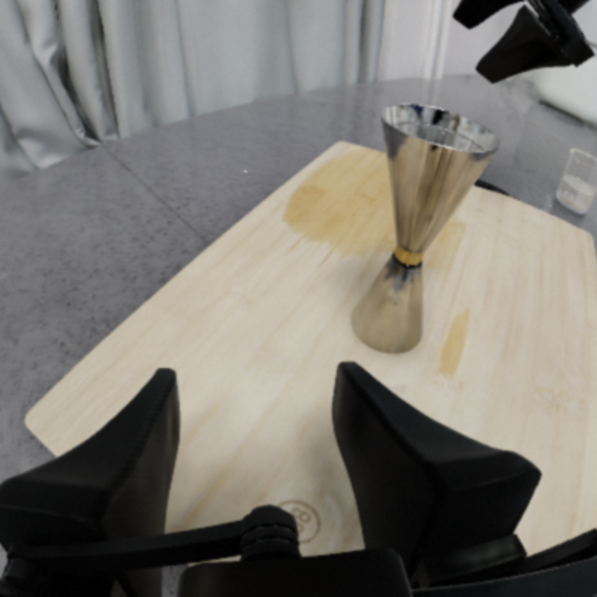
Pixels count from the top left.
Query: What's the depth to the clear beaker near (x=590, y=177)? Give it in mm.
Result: about 340 millimeters
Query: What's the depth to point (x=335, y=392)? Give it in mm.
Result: about 124 millimeters
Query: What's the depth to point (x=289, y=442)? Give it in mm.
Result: about 165 millimeters
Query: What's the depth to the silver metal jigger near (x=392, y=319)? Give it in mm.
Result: about 192 millimeters
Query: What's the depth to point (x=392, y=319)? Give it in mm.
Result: about 192 millimeters
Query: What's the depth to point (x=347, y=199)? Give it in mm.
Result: about 308 millimeters
